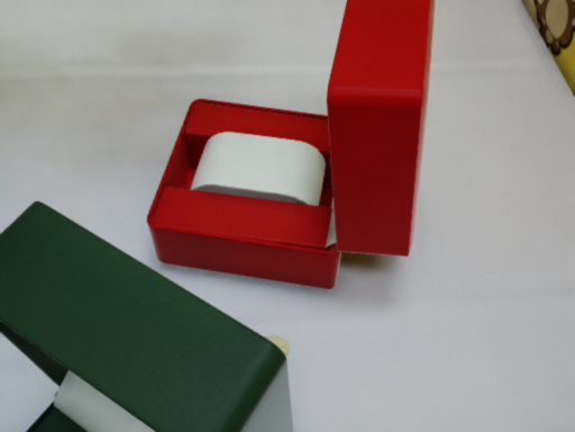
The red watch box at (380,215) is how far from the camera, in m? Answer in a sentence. From the look of it, the red watch box at (380,215) is 0.293 m from the camera.
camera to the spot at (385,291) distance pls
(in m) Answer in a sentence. The camera is separated from the spot at (385,291) by 0.359 m.
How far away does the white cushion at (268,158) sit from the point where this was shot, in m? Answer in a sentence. The image puts the white cushion at (268,158) at a depth of 0.359 m.
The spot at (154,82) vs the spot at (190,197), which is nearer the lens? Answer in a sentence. The spot at (154,82) and the spot at (190,197) differ in depth, and the closer of them is the spot at (190,197).
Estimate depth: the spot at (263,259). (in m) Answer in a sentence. From the look of it, the spot at (263,259) is 0.340 m from the camera.
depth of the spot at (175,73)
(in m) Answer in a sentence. In camera coordinates, the spot at (175,73) has a depth of 0.469 m.
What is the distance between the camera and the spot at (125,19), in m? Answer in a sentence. Looking through the camera, the spot at (125,19) is about 0.508 m away.
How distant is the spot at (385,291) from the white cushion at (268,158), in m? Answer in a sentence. The distance separating the white cushion at (268,158) and the spot at (385,291) is roughly 0.102 m.
